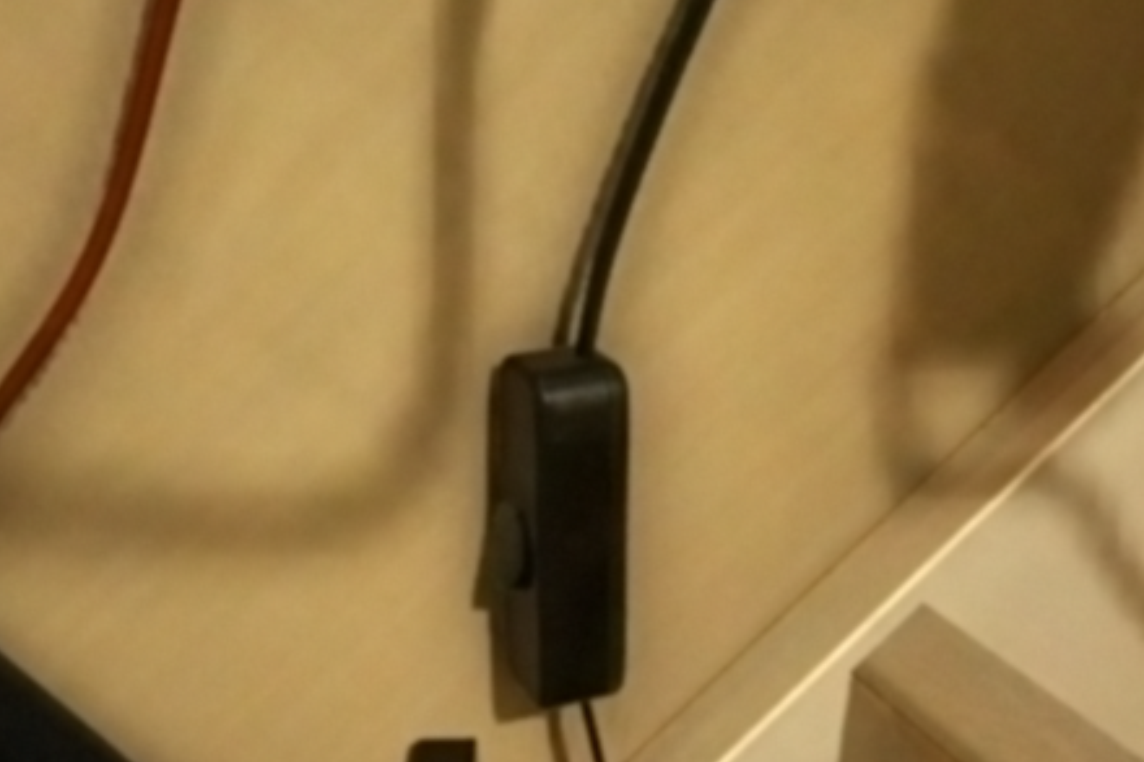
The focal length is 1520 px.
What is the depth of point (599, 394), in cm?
23.0
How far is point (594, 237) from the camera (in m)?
0.240
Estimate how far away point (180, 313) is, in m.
0.217
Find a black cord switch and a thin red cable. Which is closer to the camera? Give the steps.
Black cord switch: at (583, 635), depth ≈ 24.6 cm
Thin red cable: at (71, 297), depth ≈ 19.9 cm
Depths: 19.9 < 24.6
Answer: thin red cable
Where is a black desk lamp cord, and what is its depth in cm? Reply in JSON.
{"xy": [669, 76], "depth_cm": 22.5}
